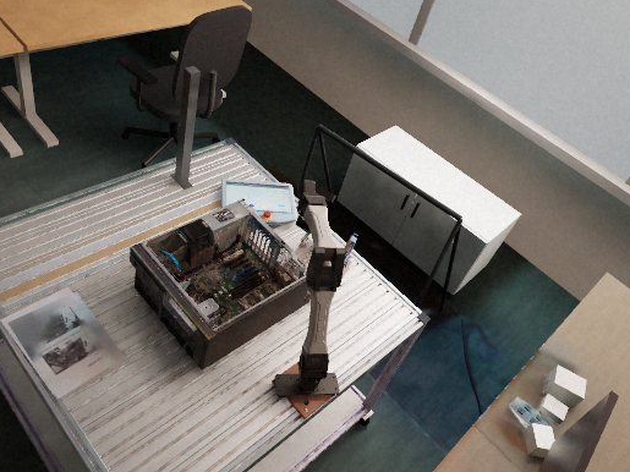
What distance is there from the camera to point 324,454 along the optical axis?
8.279 ft

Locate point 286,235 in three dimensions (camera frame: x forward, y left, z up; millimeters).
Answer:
(2219, 111, 3)

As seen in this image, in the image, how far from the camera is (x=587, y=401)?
210.7 cm

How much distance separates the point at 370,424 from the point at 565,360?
939mm

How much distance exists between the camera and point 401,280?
3.362m

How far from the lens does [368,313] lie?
2.046 m

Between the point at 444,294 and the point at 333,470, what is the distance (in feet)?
3.797

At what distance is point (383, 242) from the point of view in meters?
3.549

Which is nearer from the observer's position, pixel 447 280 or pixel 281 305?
pixel 281 305

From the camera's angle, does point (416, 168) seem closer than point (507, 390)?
No

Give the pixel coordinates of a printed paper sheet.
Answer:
(50, 328)

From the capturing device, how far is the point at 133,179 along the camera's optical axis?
7.316 feet

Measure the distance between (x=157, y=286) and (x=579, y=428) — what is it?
131.2 cm

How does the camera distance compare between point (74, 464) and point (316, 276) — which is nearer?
point (316, 276)

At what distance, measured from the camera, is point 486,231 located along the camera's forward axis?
10.041 feet

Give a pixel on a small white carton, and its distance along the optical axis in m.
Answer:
(557, 413), 2.001 m

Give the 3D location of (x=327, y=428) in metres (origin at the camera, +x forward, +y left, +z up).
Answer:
(2.446, -0.052, -0.827)

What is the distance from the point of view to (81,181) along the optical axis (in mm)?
3291

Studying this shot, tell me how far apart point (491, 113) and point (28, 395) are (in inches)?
112.73

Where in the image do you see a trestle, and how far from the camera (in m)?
[334,136], 3.003 m
